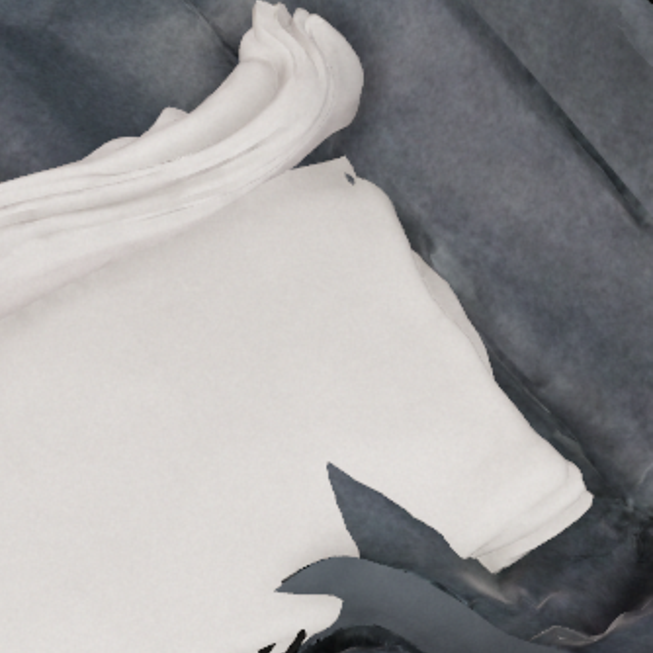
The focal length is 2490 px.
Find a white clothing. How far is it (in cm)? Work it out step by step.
Position in the image: (108, 384)
Edges: (33, 174), (287, 647)
Span in the image = sqrt((287 - 33)**2 + (647 - 174)**2) = 537 px
Physical span ~ 15.8 cm
Depth = focal length * physical span / span in the image = 2490 * 15.8 / 537 = 73.3 cm
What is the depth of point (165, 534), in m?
0.738
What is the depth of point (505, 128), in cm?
80.5
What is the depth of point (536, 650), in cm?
70.0
